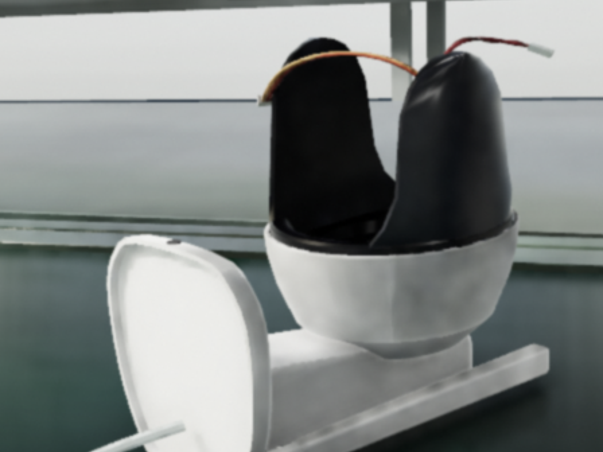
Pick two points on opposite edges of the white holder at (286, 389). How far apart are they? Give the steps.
True span ≈ 12.4 cm
Edges: (121, 374), (470, 339)
Apparent span = √((470 - 121)² + (374 - 339)²) = 351 px
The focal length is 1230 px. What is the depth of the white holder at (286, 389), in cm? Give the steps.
Distance = focal length × true span / apparent span = 1230 × 12.4 / 351 = 43.5 cm
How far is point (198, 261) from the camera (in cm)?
37.0
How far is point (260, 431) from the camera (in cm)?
37.4
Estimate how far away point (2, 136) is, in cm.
100.6
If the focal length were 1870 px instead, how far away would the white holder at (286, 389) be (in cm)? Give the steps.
Distance = focal length × true span / apparent span = 1870 × 12.4 / 351 = 66.1 cm
